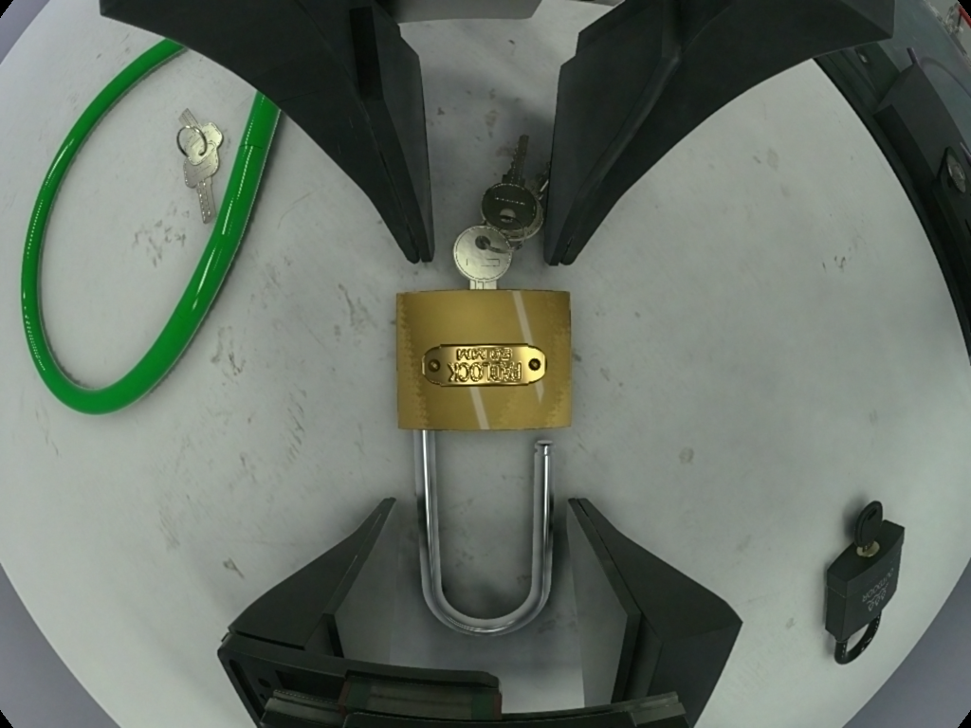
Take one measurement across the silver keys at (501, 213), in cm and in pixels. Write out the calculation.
Physical size ≈ 2.2 cm
Endpoints: (480, 200), (534, 234)
Size in the image = sqrt((534 - 480)^2 + (234 - 200)^2) = 64 px
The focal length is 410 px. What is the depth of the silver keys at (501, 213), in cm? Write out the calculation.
Distance = focal length * physical size / size in the image = 410 * 2.2 / 64 = 14.1 cm
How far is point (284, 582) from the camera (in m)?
0.085
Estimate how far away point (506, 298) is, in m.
0.128
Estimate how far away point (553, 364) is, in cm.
13.0
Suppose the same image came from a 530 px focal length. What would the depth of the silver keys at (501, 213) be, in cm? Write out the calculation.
Distance = focal length * physical size / size in the image = 530 * 2.2 / 64 = 18.2 cm
